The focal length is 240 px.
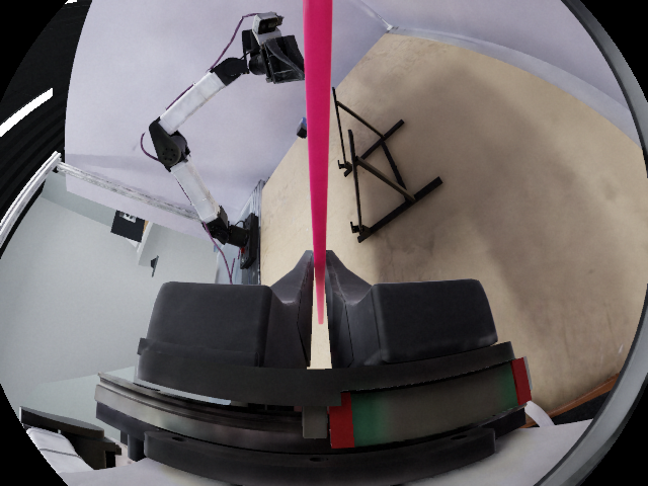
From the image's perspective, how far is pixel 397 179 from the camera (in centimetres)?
33.0

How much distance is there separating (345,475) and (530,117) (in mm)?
328

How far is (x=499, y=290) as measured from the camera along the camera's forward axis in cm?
18.2

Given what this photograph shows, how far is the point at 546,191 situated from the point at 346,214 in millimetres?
306

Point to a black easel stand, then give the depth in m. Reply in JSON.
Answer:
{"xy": [388, 219], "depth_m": 0.323}

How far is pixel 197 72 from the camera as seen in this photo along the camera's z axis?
55.9 cm

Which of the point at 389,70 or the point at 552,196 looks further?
the point at 389,70

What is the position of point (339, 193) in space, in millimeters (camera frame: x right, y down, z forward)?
(29, -92, 449)

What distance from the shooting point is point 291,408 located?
0.063m

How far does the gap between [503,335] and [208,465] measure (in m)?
0.235

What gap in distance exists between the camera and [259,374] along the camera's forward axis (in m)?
0.026

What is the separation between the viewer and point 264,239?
0.700 m

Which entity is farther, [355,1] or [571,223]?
[355,1]

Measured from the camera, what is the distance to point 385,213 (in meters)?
0.338

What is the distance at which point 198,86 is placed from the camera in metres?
0.427

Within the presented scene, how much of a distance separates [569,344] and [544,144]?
0.641 ft

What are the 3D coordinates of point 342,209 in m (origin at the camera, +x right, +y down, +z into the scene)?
(0.033, -0.060, 0.427)

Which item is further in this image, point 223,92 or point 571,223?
point 223,92
